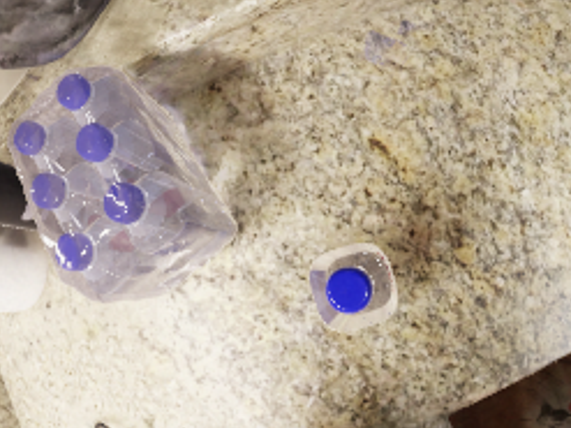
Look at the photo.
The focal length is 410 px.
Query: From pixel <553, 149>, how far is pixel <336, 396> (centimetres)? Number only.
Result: 38.0
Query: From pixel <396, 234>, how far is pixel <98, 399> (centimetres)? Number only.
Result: 44.2
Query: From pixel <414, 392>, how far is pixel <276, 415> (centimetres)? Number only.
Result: 15.8
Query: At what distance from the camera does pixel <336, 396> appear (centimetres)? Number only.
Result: 42.1
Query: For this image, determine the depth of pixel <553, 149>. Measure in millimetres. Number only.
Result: 403
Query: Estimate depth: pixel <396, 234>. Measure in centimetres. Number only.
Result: 43.1
